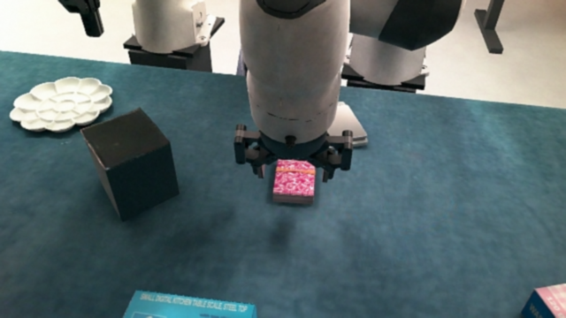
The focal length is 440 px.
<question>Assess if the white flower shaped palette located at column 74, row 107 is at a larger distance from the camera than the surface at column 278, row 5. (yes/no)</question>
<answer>Yes.</answer>
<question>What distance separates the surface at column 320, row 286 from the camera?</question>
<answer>Depth: 21.3 inches.</answer>
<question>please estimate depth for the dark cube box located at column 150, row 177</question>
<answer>23.7 inches.</answer>
